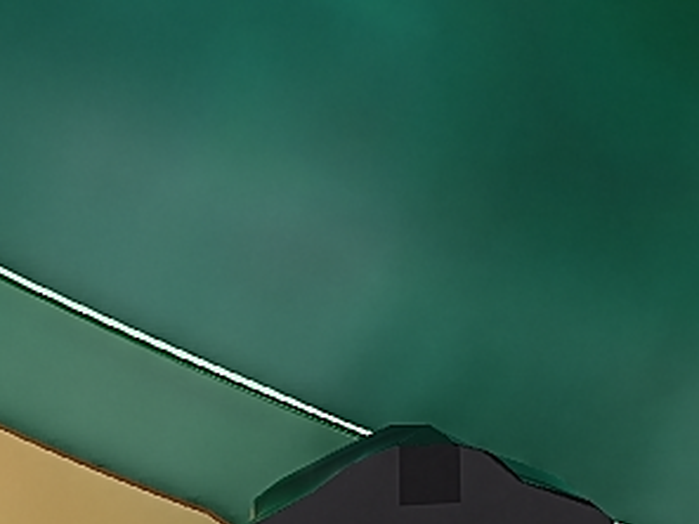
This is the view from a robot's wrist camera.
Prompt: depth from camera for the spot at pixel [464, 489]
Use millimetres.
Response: 84

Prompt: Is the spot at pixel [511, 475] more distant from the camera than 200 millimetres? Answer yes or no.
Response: no

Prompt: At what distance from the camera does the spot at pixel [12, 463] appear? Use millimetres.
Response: 147

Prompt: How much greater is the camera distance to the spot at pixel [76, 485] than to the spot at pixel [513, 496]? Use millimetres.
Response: 63

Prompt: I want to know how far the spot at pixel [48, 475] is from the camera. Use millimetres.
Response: 147

